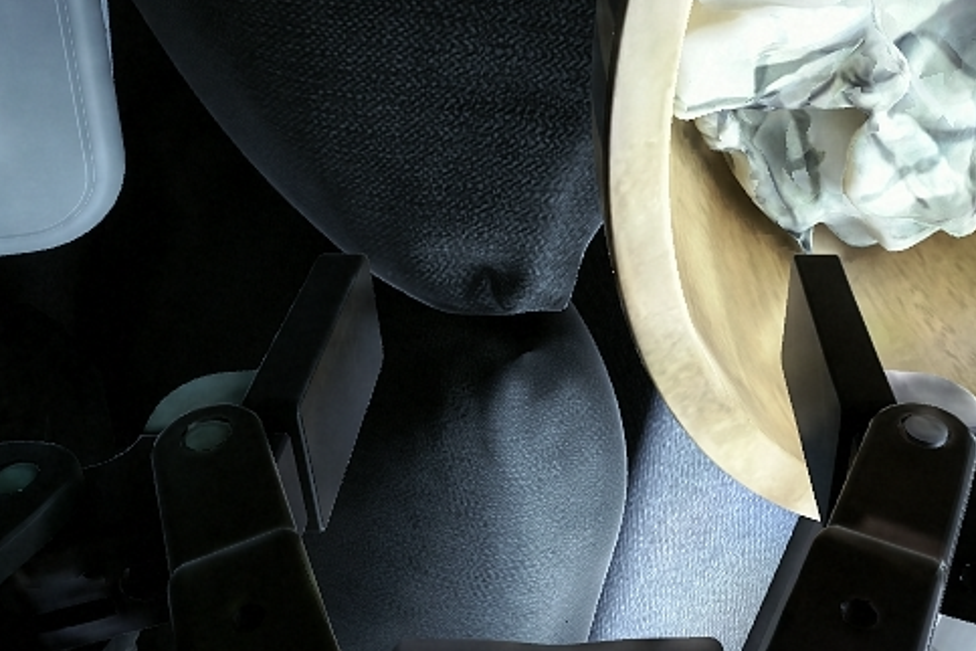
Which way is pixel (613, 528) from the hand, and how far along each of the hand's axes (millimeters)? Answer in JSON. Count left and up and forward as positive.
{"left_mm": -7, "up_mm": -256, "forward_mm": 185}
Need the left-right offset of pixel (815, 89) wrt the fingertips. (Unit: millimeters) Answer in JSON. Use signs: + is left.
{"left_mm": -71}
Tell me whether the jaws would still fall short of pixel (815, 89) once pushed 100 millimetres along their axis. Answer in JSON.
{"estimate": true}
